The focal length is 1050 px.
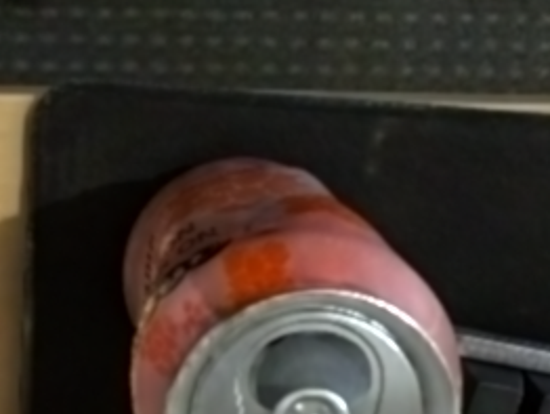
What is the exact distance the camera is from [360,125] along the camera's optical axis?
0.303 metres

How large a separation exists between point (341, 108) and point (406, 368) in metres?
0.121

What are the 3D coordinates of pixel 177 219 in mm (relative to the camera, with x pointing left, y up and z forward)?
(22, -3, 231)

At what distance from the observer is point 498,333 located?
0.319m

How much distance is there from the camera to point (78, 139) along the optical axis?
29.4 cm

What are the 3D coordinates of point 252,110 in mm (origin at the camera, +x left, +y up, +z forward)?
(6, 27, 298)

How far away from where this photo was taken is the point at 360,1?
107.6 cm

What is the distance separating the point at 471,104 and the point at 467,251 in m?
0.042

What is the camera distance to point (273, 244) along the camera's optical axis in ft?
0.644

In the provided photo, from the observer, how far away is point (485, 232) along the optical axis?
12.31 inches

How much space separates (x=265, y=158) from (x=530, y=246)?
8.2 centimetres

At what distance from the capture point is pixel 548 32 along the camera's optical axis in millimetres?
1104

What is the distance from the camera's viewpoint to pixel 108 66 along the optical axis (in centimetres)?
105.9

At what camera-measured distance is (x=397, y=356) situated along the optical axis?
0.194 meters

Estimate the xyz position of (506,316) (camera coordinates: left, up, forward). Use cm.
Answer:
(-6.8, -3.3, 31.9)
